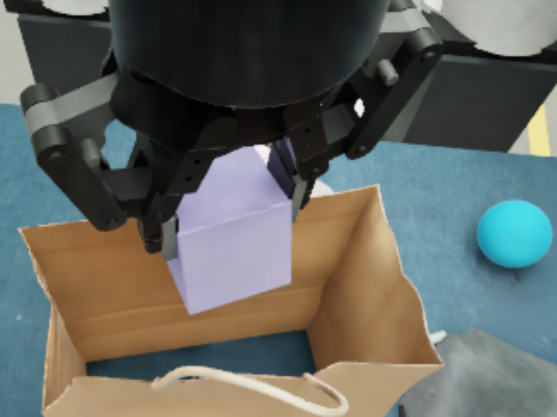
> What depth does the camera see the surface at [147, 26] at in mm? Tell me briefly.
Depth: 154 mm.
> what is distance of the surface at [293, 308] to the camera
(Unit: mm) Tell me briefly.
Its depth is about 566 mm.
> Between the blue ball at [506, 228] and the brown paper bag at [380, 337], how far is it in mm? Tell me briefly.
Approximately 248 mm.
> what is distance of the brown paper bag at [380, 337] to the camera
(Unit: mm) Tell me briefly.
I'd estimate 431 mm.
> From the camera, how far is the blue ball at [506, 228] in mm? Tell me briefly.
Roughly 627 mm from the viewpoint.
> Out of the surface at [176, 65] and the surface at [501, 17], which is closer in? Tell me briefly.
The surface at [176, 65] is closer.
